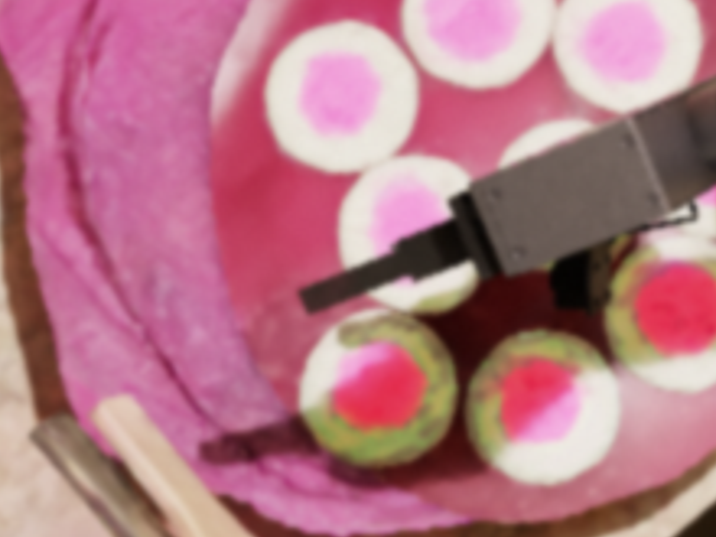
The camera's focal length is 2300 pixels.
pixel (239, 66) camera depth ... 1.3 meters.
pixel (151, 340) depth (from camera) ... 1.2 meters.
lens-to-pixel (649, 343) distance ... 1.2 meters.
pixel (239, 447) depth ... 1.2 meters.
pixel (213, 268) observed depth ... 1.2 meters.
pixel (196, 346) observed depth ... 1.2 meters.
